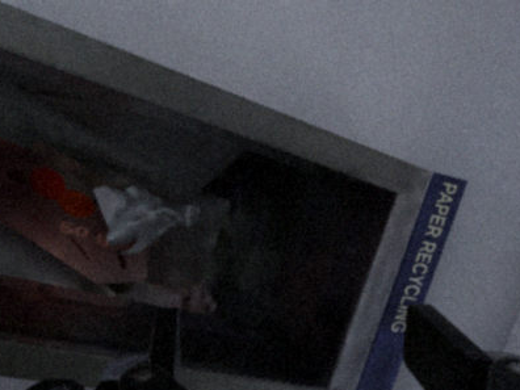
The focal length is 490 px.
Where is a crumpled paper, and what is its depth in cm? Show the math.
Location: (122, 208)
Opposite edges: (105, 219), (197, 219)
Apparent size = 197 - 105 = 92 px
Physical size: about 7.1 cm
Depth = focal length * physical size / apparent size = 490 * 7.1 / 92 = 37.8 cm
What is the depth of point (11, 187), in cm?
38.8
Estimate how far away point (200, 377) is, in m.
0.269
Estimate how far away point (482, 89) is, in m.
0.294
